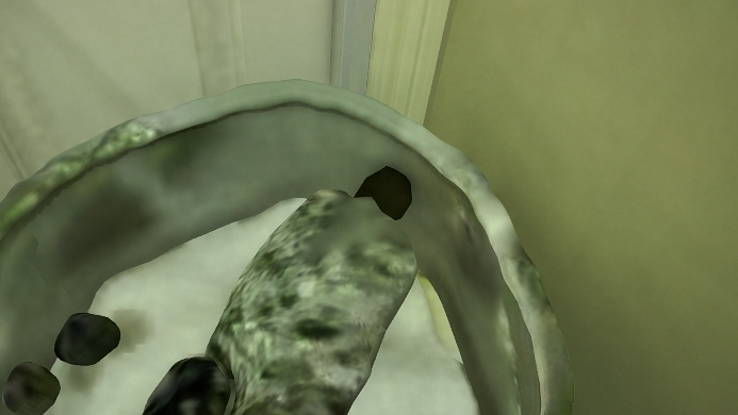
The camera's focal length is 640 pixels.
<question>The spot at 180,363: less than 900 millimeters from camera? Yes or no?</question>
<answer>yes</answer>
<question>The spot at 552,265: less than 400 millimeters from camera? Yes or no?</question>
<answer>no</answer>
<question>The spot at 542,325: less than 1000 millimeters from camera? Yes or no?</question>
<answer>yes</answer>
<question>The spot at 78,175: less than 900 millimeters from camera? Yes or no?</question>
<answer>yes</answer>
